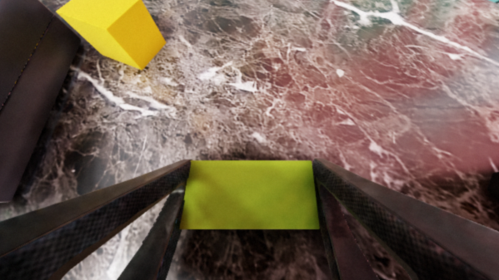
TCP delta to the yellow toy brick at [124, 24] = left: 7.9 centimetres, then up: 7.2 centimetres, then forward: 5.2 centimetres
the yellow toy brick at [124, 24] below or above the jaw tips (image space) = above
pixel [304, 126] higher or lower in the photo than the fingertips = higher
